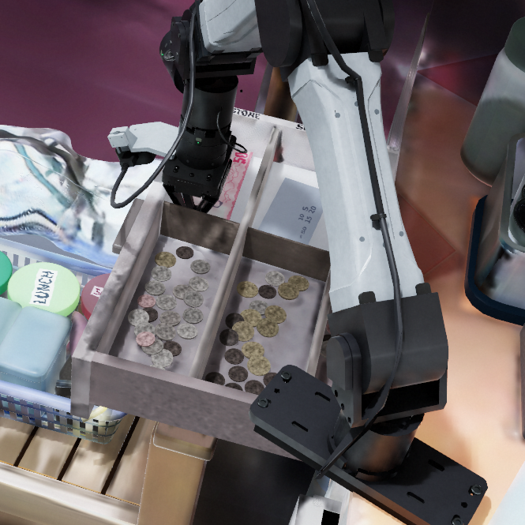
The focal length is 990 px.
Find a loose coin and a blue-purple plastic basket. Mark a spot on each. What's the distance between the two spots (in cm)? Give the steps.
Loose coin: at (253, 362), depth ≈ 106.1 cm
Blue-purple plastic basket: at (56, 425), depth ≈ 133.1 cm
Gap in the image plane ≈ 27.7 cm
Depth gap = 133.1 − 106.1 = 27.0 cm
Distance = √(gap in the image plane² + depth gap²) = √(27.7² + 27.0²) = 38.7 cm
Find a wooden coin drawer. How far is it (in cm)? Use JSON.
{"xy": [174, 389], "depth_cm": 96.5}
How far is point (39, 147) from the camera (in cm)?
133.7
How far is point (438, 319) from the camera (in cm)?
74.9
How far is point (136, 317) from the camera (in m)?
1.08
